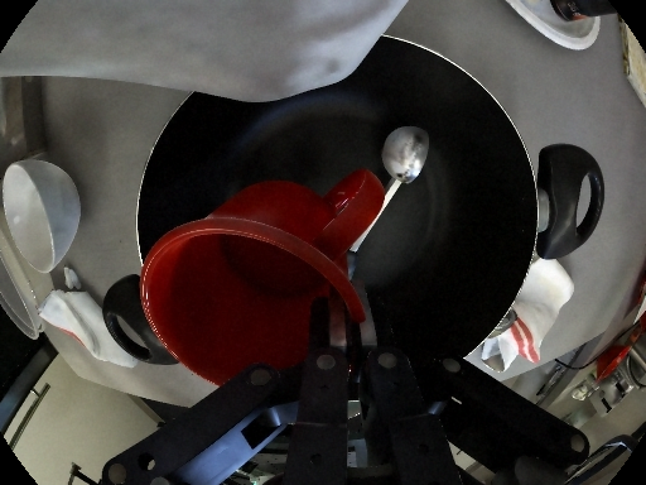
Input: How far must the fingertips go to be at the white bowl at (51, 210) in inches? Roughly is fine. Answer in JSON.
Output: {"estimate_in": 11}
